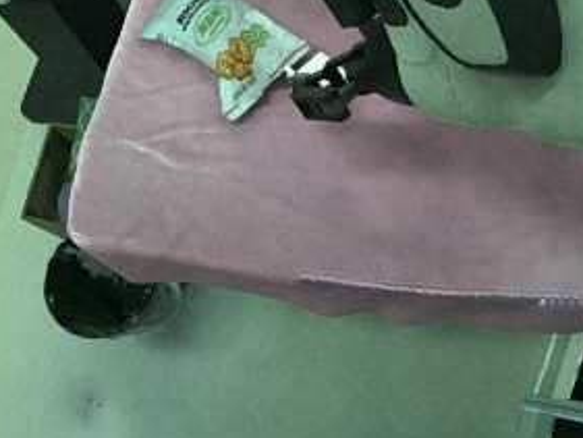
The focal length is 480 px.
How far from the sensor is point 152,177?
0.50m

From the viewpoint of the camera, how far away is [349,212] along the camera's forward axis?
475mm

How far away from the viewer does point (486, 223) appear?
46.0 cm

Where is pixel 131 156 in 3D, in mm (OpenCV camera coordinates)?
(-178, -68, 511)

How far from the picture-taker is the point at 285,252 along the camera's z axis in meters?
0.47

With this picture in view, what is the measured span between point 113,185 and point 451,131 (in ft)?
1.22

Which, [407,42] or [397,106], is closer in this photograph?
[407,42]

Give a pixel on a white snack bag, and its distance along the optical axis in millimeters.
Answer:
(191, 25), 514 millimeters

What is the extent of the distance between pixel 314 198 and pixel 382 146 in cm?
9.0

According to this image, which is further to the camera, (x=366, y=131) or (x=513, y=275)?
(x=366, y=131)

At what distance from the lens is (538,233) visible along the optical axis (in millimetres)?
452

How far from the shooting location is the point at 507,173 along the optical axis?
47.1cm

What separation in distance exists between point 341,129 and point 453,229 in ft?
0.51

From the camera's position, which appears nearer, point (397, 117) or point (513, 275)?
point (513, 275)

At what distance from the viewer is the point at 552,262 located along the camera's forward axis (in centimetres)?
44.3

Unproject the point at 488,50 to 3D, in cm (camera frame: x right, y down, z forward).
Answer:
(8.2, -6.4, 17.5)

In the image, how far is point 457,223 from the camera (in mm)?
463

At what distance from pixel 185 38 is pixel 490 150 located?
36.6 centimetres
